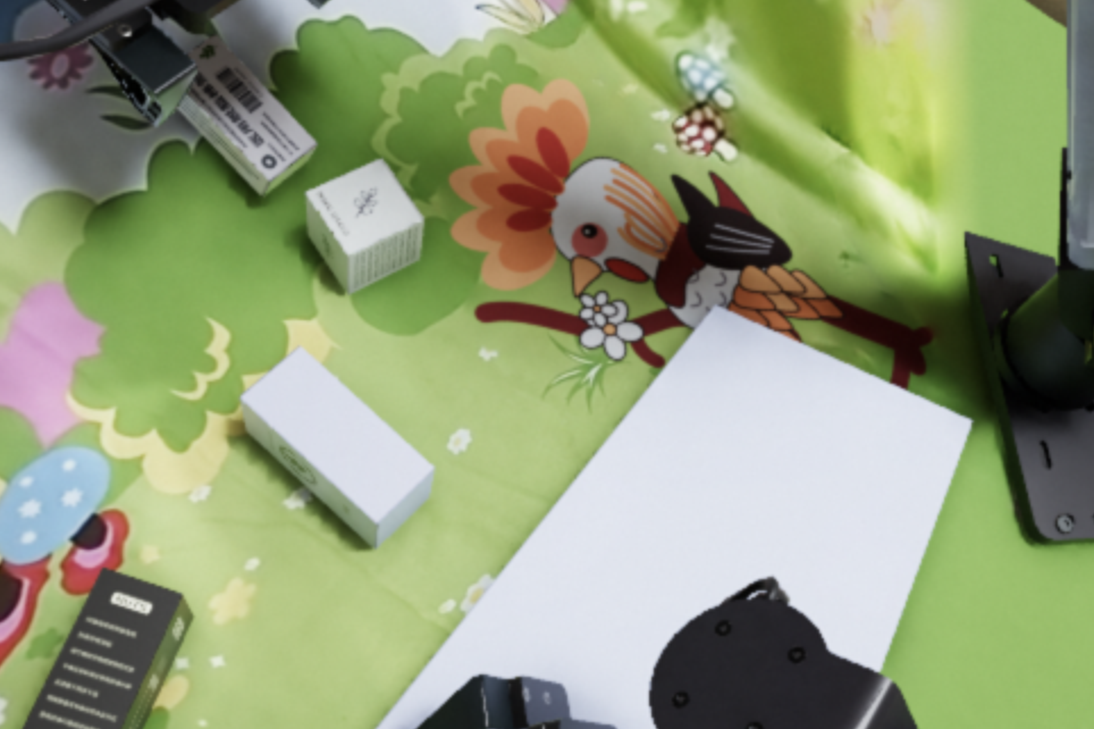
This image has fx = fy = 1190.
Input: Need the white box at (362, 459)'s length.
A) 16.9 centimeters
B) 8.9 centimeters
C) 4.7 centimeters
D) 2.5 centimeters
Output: B
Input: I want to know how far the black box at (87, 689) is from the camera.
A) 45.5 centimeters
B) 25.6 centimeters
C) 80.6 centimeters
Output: A
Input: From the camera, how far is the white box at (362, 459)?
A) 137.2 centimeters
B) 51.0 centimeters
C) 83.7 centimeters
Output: B
